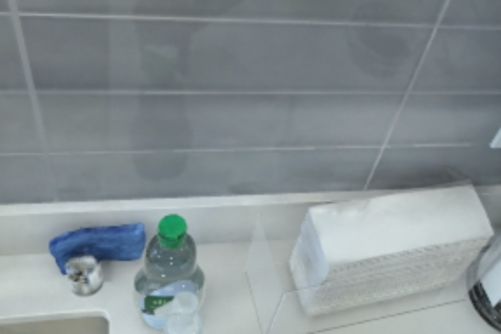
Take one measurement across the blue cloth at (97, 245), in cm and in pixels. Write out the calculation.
Physical span ≈ 11.5 cm
Opposite edges: (53, 255), (145, 236)
Span in pixels = √((145 - 53)² + (255 - 236)²) = 94 px
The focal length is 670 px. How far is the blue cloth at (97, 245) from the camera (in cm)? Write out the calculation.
Distance from the camera = focal length · physical span / span in pixels = 670 · 11.5 / 94 = 82.0 cm
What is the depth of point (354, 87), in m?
0.752
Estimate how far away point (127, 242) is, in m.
0.877
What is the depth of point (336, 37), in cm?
68.2
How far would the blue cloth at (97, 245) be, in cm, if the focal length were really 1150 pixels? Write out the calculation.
Distance from the camera = focal length · physical span / span in pixels = 1150 · 11.5 / 94 = 140.7 cm
